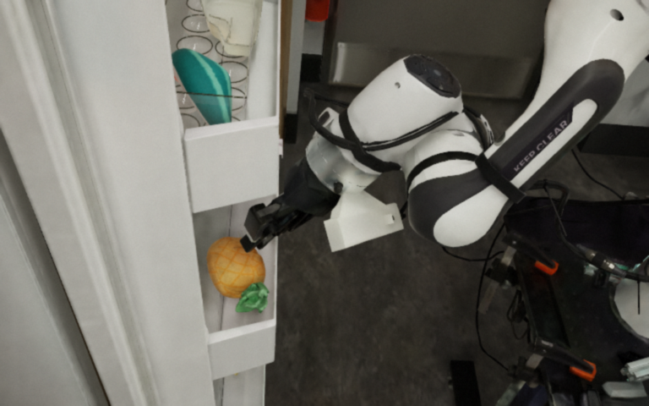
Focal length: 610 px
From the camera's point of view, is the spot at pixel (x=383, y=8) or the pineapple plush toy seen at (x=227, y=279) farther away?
The spot at pixel (x=383, y=8).
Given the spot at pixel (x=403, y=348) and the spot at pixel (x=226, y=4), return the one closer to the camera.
The spot at pixel (x=226, y=4).
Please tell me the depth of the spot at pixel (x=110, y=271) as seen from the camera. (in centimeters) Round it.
61 cm.
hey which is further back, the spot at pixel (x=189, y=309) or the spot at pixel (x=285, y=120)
The spot at pixel (x=285, y=120).
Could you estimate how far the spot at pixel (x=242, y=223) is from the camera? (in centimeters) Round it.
101 cm.
